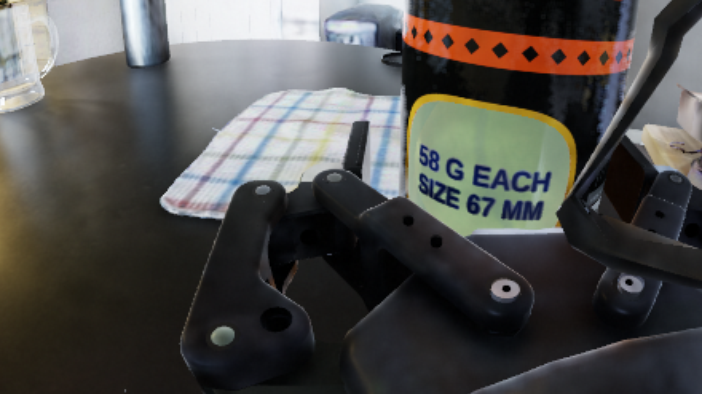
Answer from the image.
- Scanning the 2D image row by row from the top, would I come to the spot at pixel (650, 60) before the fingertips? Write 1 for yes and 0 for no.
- 1.
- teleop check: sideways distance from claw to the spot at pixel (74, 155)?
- 37.2 centimeters to the left.
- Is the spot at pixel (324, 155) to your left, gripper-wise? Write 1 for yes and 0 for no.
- 1
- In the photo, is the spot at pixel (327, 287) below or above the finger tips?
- Below.
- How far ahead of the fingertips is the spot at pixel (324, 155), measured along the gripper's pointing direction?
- 18.1 centimeters.
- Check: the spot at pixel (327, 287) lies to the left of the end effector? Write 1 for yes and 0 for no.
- 1
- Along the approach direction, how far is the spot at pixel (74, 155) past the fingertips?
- 16.4 centimeters.
